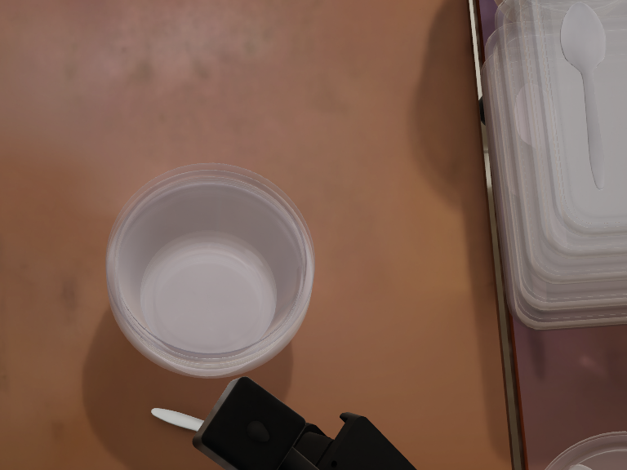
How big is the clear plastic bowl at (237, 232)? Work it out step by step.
Physical size ≈ 11.7 cm
Edges: (105, 262), (314, 262)
Size in pixels = 314 - 105 = 209 px
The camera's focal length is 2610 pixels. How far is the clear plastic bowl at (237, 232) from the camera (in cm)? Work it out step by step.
Depth = focal length × physical size / size in pixels = 2610 × 11.7 / 209 = 146.1 cm
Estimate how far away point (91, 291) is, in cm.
155.6
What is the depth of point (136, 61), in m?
1.605
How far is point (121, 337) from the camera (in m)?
1.547
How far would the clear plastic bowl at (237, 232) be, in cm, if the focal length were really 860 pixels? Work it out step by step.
Depth = focal length × physical size / size in pixels = 860 × 11.7 / 209 = 48.1 cm
